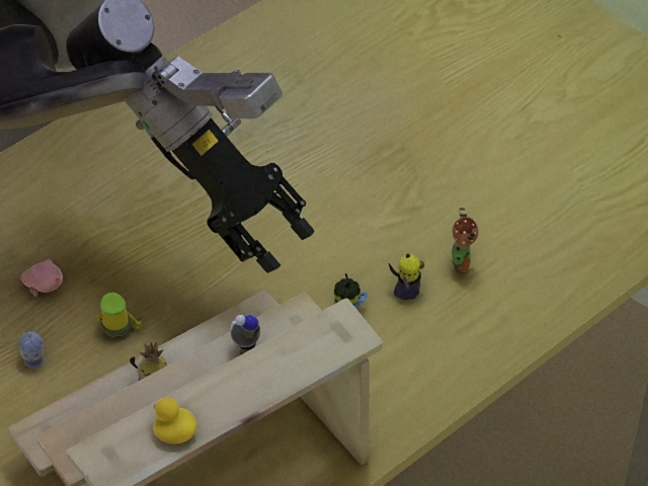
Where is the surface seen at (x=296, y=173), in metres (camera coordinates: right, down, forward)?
(-0.031, -0.076, 2.041)

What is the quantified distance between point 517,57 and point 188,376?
0.663 metres

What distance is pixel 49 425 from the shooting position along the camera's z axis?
175.3 centimetres

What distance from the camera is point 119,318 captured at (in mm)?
1867

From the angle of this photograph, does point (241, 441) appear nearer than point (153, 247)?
Yes

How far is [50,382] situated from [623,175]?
0.666m

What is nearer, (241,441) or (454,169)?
(241,441)

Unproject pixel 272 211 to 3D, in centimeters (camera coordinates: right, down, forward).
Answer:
(-5.5, -3.4, 200.4)

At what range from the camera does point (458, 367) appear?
6.122 ft

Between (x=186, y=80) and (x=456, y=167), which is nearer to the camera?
(x=186, y=80)

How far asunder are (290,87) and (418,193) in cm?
21.8

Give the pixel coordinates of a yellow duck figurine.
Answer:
(183, 427)

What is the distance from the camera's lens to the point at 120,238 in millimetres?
1978

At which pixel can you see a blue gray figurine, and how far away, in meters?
(239, 330), 1.703 meters

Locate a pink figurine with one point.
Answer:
(51, 275)

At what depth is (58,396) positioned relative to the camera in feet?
6.037

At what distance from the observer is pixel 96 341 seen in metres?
1.886

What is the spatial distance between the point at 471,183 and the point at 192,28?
1355 mm

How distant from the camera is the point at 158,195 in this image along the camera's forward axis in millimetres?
2018

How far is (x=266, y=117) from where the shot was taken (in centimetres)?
209.8
